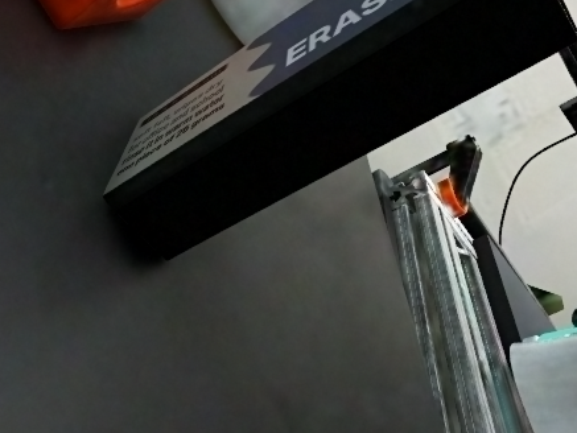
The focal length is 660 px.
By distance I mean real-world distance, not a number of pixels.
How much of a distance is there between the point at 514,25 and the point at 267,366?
0.132 metres

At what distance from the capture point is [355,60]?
15.8 cm

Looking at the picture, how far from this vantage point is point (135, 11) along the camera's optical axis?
0.806 ft

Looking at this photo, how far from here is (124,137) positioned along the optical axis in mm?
214

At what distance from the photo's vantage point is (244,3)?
339 mm

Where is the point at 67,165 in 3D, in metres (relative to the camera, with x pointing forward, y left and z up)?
(0.182, 0.063, 0.014)

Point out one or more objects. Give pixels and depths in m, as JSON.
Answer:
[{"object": "black box", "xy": [383, 81], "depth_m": 0.161}]

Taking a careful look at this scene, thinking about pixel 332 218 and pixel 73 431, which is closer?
pixel 73 431

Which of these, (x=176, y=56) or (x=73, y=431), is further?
(x=176, y=56)

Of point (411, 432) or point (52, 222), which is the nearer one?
point (52, 222)

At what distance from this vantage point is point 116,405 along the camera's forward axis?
0.517ft

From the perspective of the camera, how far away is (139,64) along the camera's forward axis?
246 mm

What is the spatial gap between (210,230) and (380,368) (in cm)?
14.6

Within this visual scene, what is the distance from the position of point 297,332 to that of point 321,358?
1.6cm

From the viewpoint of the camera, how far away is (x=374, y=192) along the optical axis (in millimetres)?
438

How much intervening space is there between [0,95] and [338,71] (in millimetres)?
91

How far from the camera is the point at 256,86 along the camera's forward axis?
0.173 m

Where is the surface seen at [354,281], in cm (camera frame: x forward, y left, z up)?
(33.1, -3.2, -3.2)
